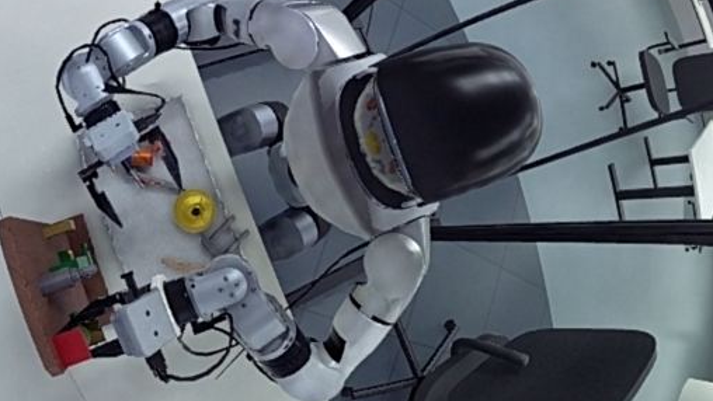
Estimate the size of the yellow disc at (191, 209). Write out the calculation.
Physical size ≈ 6.9 cm
Endpoints: (175, 201), (213, 220)
Size in pixels = √((213 − 175)² + (220 − 201)²) = 42 px
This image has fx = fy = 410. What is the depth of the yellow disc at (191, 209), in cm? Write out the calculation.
Distance = focal length × physical size ÷ size in pixels = 410 × 6.9 ÷ 42 = 67.4 cm
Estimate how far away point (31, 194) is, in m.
0.554
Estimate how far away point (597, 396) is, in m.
0.732
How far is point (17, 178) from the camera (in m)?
0.542
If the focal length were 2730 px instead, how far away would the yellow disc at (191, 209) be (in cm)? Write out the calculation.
Distance = focal length × physical size ÷ size in pixels = 2730 × 6.9 ÷ 42 = 448.5 cm
